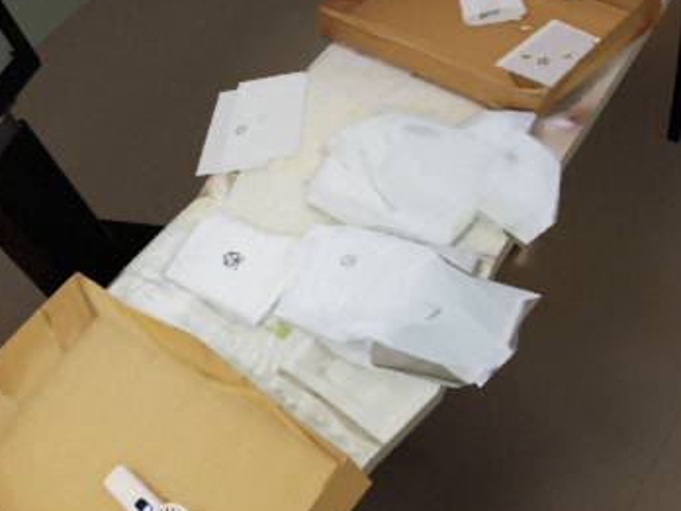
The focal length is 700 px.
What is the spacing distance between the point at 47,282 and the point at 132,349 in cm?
53.5

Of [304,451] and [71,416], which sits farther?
[71,416]

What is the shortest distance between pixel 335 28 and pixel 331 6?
0.05m

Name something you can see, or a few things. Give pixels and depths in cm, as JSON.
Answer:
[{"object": "brown cardboard box", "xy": [6, 466], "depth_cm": 76.6}]

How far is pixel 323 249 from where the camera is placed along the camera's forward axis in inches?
32.45

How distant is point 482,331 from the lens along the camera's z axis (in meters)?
0.68

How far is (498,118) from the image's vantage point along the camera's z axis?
2.936ft

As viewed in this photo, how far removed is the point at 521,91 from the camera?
2.919 feet

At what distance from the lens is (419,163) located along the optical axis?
0.85 m

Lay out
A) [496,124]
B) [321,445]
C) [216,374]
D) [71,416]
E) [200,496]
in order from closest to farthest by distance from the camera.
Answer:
[321,445] < [200,496] < [216,374] < [71,416] < [496,124]

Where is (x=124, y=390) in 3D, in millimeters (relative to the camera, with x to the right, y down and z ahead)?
(-257, 158, 795)

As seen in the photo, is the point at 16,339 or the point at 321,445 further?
the point at 16,339

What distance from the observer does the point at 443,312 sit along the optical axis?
0.71 meters

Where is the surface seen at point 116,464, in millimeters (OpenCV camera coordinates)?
(-252, 233, 735)

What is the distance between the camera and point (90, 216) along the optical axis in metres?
1.25

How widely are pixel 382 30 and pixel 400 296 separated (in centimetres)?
47.7

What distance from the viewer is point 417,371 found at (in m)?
0.66
